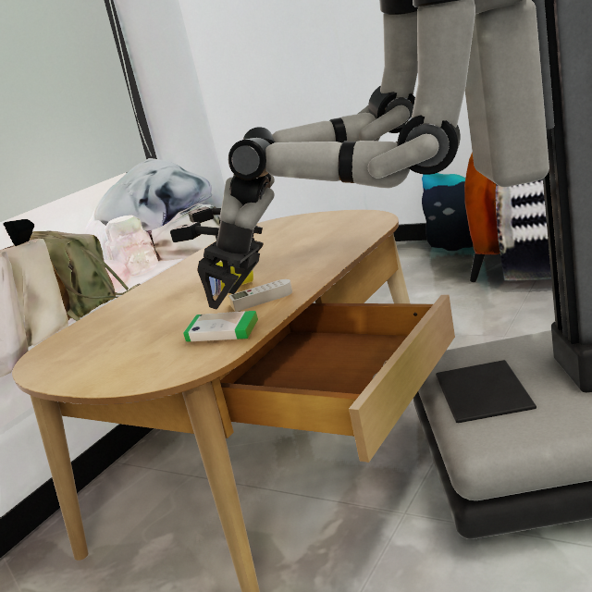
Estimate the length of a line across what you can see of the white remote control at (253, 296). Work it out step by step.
Real size ≈ 12.4 cm
Endpoints: (230, 304), (291, 285)
Size in pixels = √((291 - 230)² + (304 - 285)²) = 64 px
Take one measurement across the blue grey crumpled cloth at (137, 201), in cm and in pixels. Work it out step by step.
Real size ≈ 29.7 cm
Endpoints: (102, 223), (189, 171)
Size in pixels = √((189 - 102)² + (223 - 171)²) = 101 px
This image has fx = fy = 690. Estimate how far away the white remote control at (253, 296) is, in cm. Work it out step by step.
Depth = focal length · real size / size in pixels = 690 · 12.4 / 64 = 133.7 cm
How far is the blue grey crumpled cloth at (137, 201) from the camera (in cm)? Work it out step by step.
Depth = focal length · real size / size in pixels = 690 · 29.7 / 101 = 202.9 cm
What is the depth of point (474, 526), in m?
1.186
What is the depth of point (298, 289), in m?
1.385
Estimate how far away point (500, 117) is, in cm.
110.9
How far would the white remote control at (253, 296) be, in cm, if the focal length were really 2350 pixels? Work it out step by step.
Depth = focal length · real size / size in pixels = 2350 · 12.4 / 64 = 455.3 cm
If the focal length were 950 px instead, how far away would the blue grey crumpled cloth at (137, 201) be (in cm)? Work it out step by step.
Depth = focal length · real size / size in pixels = 950 · 29.7 / 101 = 279.4 cm
